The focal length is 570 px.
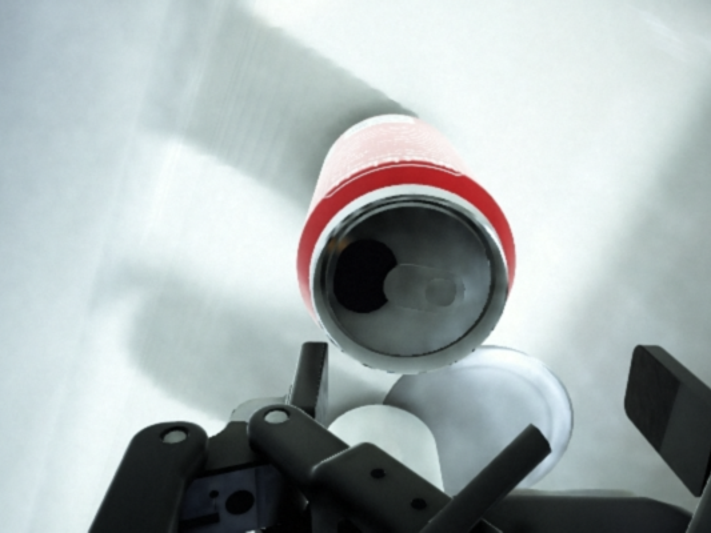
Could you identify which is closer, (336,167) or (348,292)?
(348,292)

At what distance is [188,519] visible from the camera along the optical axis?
107mm

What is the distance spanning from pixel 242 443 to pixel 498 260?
83 millimetres

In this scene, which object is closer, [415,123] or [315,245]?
[315,245]

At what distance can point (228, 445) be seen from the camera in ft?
0.371

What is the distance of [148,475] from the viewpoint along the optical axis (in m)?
0.096

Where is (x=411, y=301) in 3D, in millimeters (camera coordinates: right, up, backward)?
(16, -10, -160)

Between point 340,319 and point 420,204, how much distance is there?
1.59 inches

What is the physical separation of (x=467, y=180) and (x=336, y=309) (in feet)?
0.170

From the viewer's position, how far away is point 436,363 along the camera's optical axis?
166mm

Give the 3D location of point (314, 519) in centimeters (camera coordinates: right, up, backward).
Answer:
(-0.7, -4.3, -9.6)

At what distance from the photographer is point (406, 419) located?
301 mm

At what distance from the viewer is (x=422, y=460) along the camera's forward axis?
27.8cm

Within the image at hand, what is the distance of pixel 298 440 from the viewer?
104mm

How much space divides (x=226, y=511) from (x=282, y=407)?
0.072 ft

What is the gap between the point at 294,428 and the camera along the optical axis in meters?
0.108

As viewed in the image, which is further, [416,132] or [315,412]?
[416,132]
